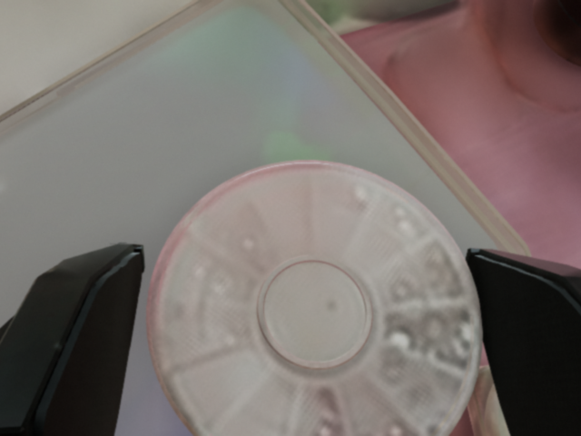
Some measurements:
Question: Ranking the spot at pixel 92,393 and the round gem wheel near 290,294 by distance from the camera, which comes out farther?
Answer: round gem wheel near 290,294

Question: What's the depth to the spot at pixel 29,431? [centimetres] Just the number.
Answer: 5.5

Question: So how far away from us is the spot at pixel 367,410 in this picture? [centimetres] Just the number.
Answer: 9.6

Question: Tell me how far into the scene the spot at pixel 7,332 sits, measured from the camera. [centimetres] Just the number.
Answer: 6.5

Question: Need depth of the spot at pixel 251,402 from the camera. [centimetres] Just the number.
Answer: 9.5

